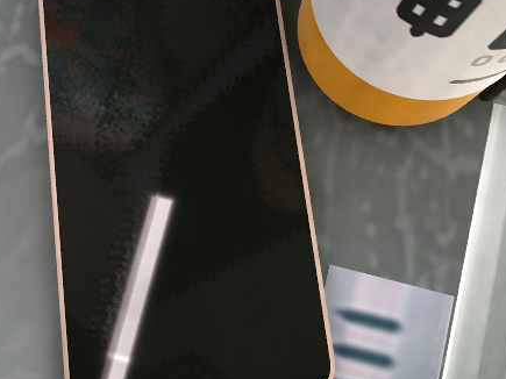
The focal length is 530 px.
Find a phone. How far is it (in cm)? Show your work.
Pixel: (169, 237)
Endpoints: (51, 177), (303, 159)
Apparent size = √((303 - 51)² + (177 - 159)²) = 253 px
Physical size ≈ 7.6 cm
Depth = focal length × physical size / apparent size = 530 × 7.6 / 253 = 15.9 cm
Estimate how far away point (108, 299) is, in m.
0.155
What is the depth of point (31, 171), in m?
0.170
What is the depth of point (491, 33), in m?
0.111
